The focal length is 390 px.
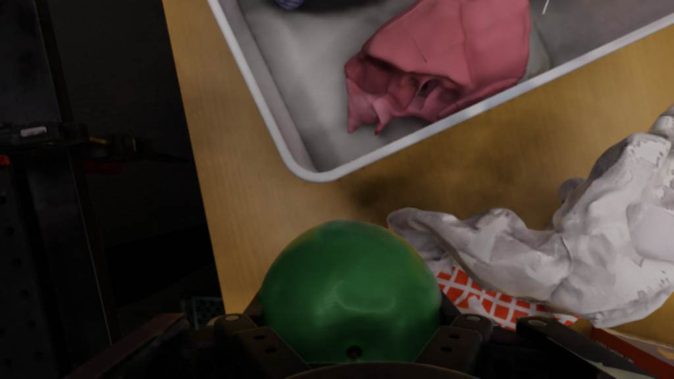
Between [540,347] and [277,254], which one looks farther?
[277,254]

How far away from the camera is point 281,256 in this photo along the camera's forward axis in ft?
0.509

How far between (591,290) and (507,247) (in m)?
0.048

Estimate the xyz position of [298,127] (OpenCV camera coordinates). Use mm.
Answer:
(-40, -64, 402)

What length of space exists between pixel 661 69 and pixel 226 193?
1.551 feet

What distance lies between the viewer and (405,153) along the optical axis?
405mm

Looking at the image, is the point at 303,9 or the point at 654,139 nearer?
the point at 654,139

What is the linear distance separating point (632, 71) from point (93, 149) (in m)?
0.544

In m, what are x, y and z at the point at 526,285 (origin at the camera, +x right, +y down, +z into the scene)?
(0.110, 0.056, 0.226)

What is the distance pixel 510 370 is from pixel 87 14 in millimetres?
1444

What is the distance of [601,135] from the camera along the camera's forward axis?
404 mm

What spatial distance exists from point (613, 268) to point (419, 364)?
21.1cm

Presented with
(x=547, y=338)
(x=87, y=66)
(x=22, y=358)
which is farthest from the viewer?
(x=87, y=66)

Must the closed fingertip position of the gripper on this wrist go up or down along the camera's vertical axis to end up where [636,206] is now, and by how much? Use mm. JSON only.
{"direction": "up", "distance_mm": 44}

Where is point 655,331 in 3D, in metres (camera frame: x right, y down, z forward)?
(0.328, 0.147, 0.400)

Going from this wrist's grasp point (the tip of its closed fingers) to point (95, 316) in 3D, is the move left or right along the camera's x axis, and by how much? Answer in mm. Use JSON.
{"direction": "left", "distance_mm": 206}

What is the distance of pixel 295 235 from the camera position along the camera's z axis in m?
0.404

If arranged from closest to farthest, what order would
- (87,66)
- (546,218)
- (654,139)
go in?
(654,139), (546,218), (87,66)

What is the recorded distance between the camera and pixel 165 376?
0.119 meters

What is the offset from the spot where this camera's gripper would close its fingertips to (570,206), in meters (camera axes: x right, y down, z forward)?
(0.135, -0.044, 0.051)

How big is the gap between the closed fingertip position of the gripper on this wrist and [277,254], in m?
0.233

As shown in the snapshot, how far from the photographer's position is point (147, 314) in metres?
1.152

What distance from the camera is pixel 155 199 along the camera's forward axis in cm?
115.8

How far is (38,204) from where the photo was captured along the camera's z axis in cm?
32.4

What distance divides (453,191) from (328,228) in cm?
27.9

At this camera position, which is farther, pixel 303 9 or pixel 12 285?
pixel 303 9

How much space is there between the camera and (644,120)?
40.4 centimetres
